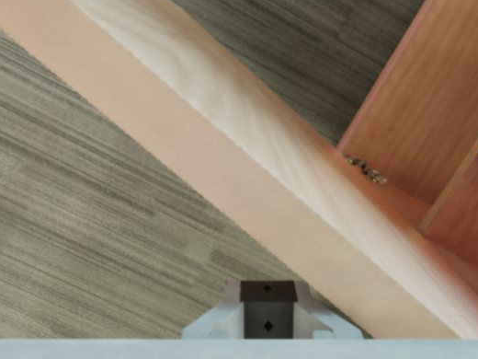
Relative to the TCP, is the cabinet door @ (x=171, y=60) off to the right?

no

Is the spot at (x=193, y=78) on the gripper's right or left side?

left

